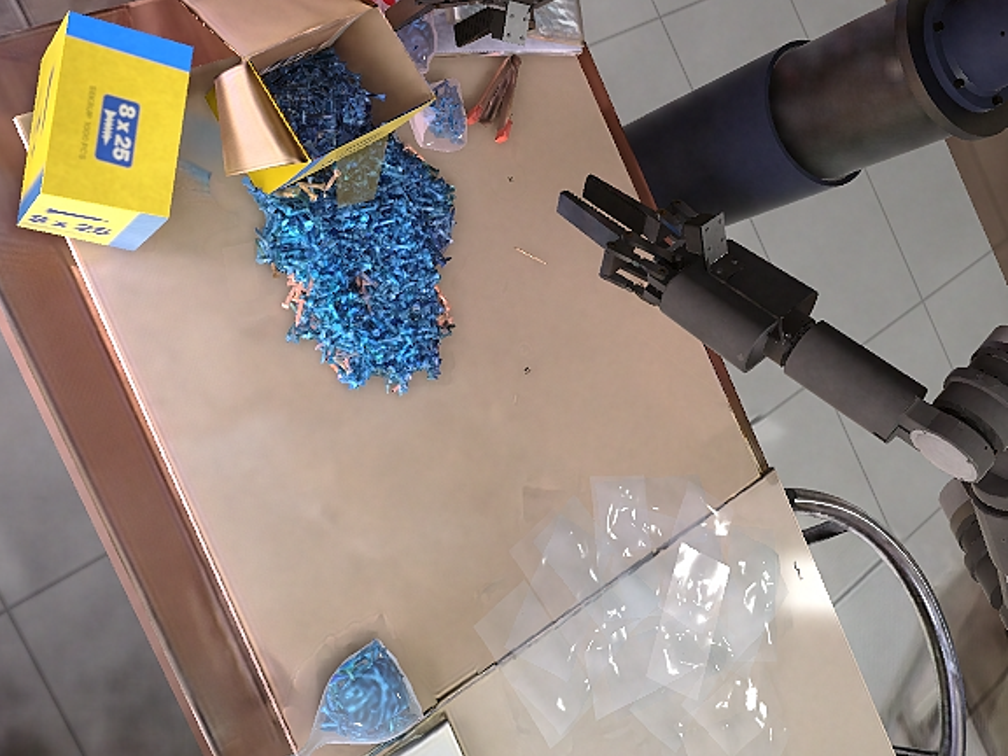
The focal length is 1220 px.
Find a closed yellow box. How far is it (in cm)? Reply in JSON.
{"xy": [83, 109], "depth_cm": 89.3}
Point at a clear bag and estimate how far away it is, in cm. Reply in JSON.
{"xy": [616, 616], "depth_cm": 117.7}
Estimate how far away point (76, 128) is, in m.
0.887
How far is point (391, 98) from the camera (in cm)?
109.7
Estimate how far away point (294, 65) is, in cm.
108.7
